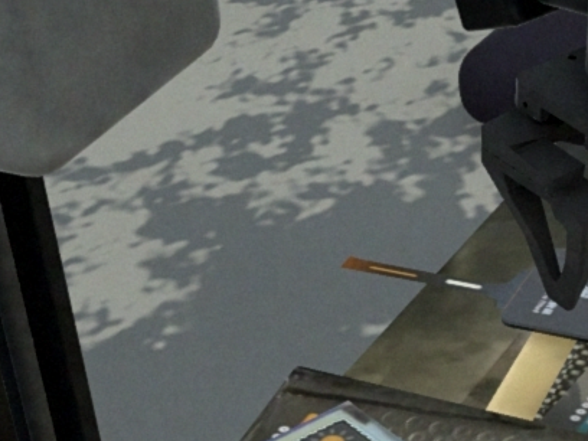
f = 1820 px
Q: Quick check: how far is the spot at pixel x=64, y=286 from the dark grey phone screen at x=503, y=294?
A: Approx. 28.6 centimetres
Q: Depth ordering question: the spot at pixel x=516, y=196 in front of the dark grey phone screen at x=503, y=294 relative to the camera?
A: Yes
Q: The spot at pixel x=526, y=91 and the spot at pixel x=64, y=286: which of them is farther from the lens?
A: The spot at pixel x=64, y=286
Q: Say how far the spot at pixel x=516, y=196 is from the spot at pixel x=574, y=179.
A: Approx. 3.7 centimetres
Q: Camera distance of the spot at pixel x=525, y=278?
A: Approx. 93.8 centimetres
Q: How much depth separates the spot at pixel x=84, y=97 from the spot at pixel x=473, y=79?
A: Approx. 179.0 centimetres
